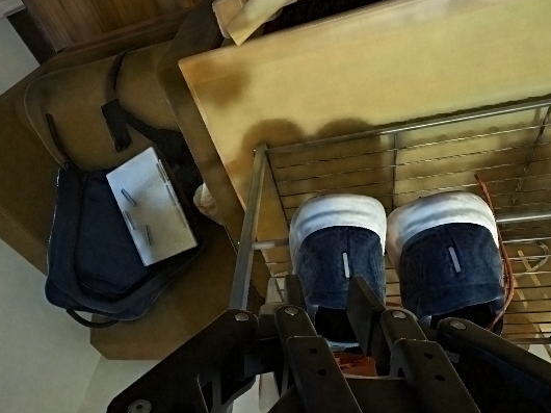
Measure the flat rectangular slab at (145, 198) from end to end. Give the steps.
Actual size ≈ 29.7 cm
Edge pixels: (129, 160), (171, 255)
Size in the image = √((171 - 129)² + (255 - 160)²) = 104 px
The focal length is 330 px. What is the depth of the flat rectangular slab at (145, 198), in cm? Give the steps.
Depth = focal length · actual size / size in the image = 330 · 29.7 / 104 = 94.2 cm
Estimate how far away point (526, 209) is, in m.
0.591
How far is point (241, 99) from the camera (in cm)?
49.0
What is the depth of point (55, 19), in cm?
111.7
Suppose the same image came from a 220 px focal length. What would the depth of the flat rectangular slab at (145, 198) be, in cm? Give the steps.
Depth = focal length · actual size / size in the image = 220 · 29.7 / 104 = 62.8 cm
